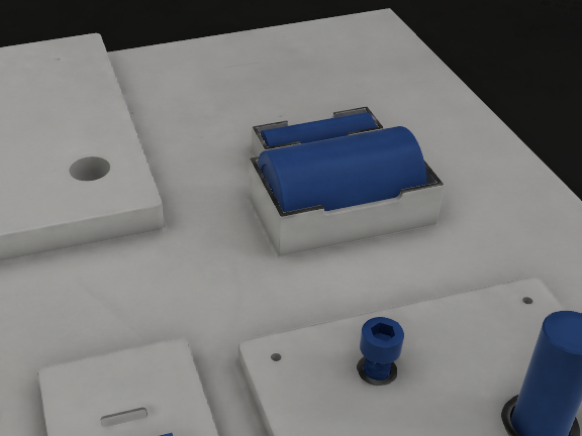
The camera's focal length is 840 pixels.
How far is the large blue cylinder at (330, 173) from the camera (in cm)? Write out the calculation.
Real size ≈ 5.9 cm
Endpoints: (269, 185), (423, 157)
Apparent size = √((423 - 269)² + (185 - 157)²) = 157 px
Depth = focal length × real size / apparent size = 840 × 5.9 / 157 = 31.6 cm
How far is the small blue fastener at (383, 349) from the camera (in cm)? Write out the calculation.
Real size ≈ 1.2 cm
Endpoints: (359, 345), (400, 352)
Apparent size = √((400 - 359)² + (352 - 345)²) = 42 px
Depth = focal length × real size / apparent size = 840 × 1.2 / 42 = 24.0 cm
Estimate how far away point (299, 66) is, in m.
0.43
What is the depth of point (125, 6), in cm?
50.7
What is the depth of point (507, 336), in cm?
27.4
